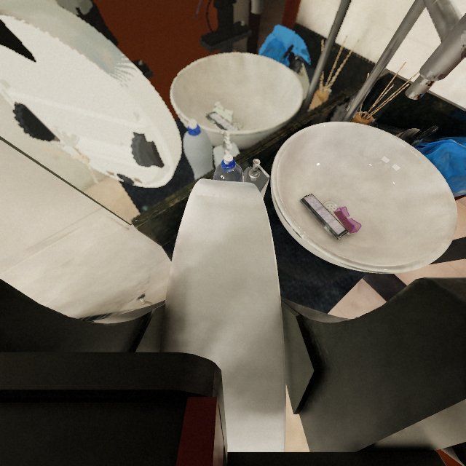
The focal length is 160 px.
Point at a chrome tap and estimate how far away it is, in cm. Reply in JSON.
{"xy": [449, 25], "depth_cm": 21.5}
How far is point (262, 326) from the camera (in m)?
0.088
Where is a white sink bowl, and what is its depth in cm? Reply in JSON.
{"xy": [359, 170], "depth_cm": 51.0}
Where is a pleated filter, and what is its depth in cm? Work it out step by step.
Location: (330, 225)
Endpoints: (305, 195), (342, 236)
Apparent span = √((342 - 305)² + (236 - 195)²) = 55 px
True span ≈ 15.0 cm
Depth = focal length × true span / apparent span = 160 × 15.0 / 55 = 43.6 cm
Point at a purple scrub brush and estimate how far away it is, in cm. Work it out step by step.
Location: (352, 226)
Endpoints: (337, 208), (356, 232)
Apparent span = √((356 - 337)² + (232 - 208)²) = 31 px
True span ≈ 8.2 cm
Depth = focal length × true span / apparent span = 160 × 8.2 / 31 = 42.3 cm
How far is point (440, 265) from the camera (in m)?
1.266
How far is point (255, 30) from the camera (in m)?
0.224
